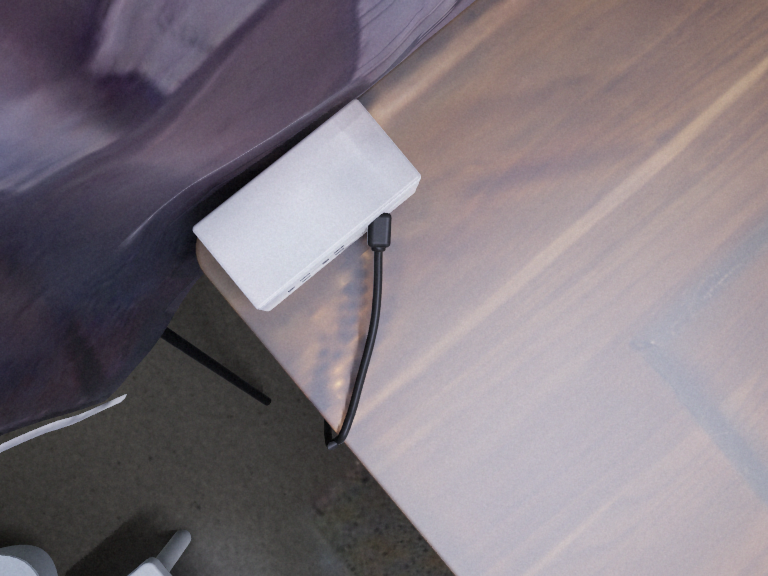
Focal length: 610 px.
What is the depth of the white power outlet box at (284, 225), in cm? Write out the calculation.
Real size ≈ 13.9 cm
Endpoints: (227, 272), (390, 139)
Apparent size = √((390 − 227)² + (272 − 139)²) = 210 px
Distance = focal length × real size ÷ apparent size = 610 × 13.9 ÷ 210 = 40.4 cm
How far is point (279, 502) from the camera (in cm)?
128.5
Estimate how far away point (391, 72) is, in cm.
45.7
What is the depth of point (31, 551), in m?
1.211
